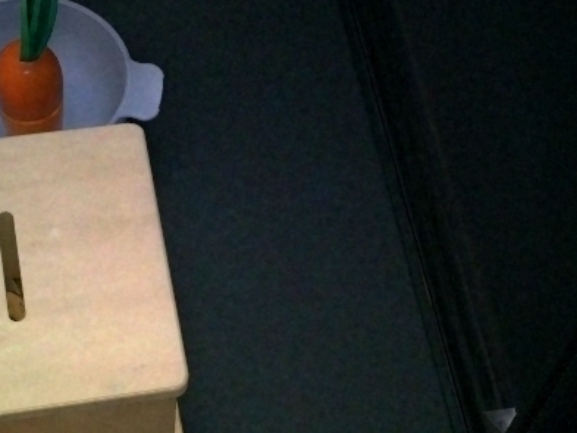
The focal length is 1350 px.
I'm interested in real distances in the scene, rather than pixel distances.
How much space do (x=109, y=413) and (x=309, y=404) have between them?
5.34 inches

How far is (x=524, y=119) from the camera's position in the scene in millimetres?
633

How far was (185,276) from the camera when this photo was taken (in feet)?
2.485

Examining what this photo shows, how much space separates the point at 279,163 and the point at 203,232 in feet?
0.219

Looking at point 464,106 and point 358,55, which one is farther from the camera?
point 358,55

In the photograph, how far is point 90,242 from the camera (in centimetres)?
63.7

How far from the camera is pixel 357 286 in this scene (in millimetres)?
764

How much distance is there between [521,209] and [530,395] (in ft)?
0.308

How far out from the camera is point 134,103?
0.752 meters

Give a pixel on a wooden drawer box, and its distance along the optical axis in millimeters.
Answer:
[81,232], 640 millimeters

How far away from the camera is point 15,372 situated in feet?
1.964

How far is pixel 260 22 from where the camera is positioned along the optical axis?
859 millimetres

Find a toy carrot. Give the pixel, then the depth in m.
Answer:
(31, 57), 0.718 m

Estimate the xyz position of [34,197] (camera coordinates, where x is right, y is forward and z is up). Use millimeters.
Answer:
(-123, 648, 9)

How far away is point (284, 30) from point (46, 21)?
193 mm

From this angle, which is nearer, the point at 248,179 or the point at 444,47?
the point at 444,47

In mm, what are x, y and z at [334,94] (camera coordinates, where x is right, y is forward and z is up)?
(28, 834, 75)

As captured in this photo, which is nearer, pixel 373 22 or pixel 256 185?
pixel 256 185

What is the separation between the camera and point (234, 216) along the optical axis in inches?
30.75
